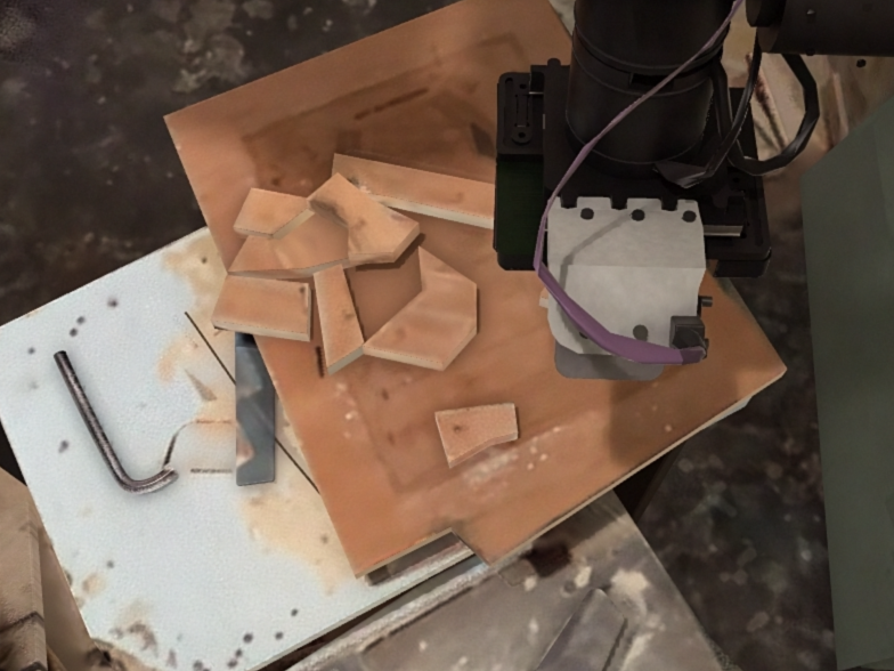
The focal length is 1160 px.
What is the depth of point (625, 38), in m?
0.409
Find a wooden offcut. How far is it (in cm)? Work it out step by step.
Position in the image: (408, 341)
Edges: (406, 362), (458, 271)
Span in the image = sqrt((458 - 406)**2 + (362 - 271)**2) = 105 px
True span ~ 6.1 cm
Distance from the camera = focal length * true span / span in the image = 1160 * 6.1 / 105 = 67.4 cm
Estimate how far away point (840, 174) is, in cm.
127.6
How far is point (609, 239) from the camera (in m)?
0.443
